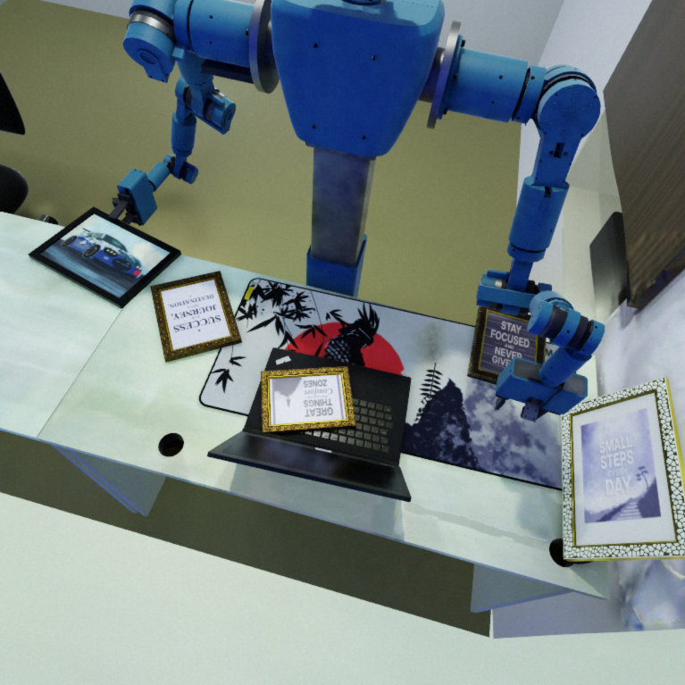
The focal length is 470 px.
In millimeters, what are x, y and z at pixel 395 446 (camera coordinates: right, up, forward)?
(116, -231, 1026)

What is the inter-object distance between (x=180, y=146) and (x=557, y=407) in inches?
49.76

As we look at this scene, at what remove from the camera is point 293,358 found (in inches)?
44.49

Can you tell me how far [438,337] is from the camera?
48.15 inches

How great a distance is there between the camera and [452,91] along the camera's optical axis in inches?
32.67

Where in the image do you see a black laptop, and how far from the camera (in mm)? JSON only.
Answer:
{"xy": [361, 453], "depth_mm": 1012}

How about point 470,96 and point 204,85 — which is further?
point 204,85

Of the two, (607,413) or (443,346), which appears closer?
(607,413)

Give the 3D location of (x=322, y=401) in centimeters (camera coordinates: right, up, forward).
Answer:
(-4.5, -13.5, 106.5)

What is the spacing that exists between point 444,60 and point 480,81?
8.0 centimetres

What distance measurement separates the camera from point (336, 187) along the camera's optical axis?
1045 mm

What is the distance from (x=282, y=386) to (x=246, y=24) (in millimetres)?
717

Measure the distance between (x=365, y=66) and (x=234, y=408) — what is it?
2.417 ft

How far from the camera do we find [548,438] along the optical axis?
1087 millimetres

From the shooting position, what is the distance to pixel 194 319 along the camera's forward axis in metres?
1.185

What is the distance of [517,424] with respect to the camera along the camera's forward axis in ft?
3.610

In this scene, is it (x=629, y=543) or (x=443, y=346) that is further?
(x=443, y=346)

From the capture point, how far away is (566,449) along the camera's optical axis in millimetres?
1056
